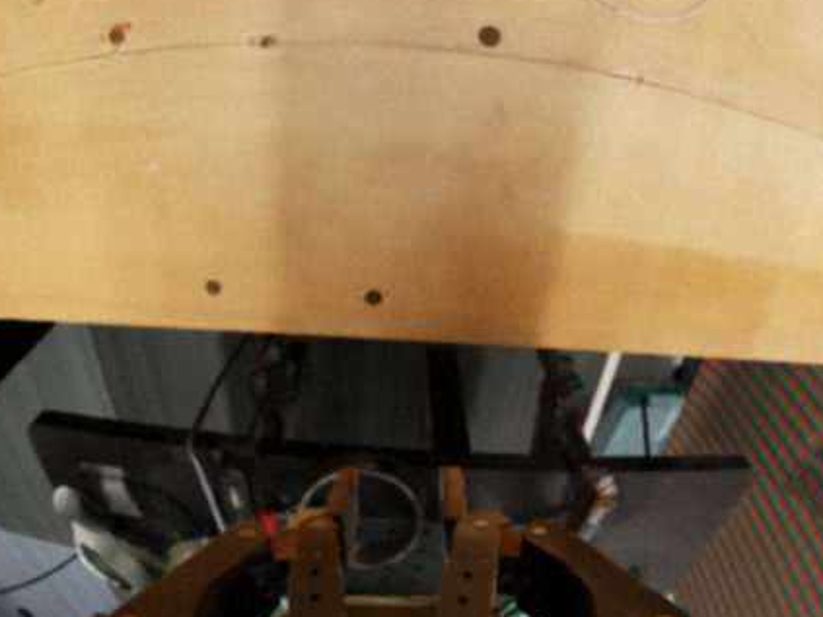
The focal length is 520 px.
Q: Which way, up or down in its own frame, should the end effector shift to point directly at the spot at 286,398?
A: down
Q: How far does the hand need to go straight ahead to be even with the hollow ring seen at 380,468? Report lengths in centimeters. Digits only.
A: 12.5
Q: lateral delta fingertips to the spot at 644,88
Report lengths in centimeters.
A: 10.7 to the right
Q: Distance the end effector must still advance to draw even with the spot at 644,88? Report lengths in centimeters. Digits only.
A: 3.9
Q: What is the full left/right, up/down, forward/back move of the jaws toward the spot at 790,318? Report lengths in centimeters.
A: 23.8 to the right / 5.4 up / 8.7 forward
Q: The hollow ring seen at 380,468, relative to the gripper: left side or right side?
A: left
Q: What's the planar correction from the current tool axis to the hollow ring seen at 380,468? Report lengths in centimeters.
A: 1.5 to the left / 5.0 down
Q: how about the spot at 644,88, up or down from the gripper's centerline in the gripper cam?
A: up
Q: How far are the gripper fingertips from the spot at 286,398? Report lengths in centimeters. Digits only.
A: 22.2
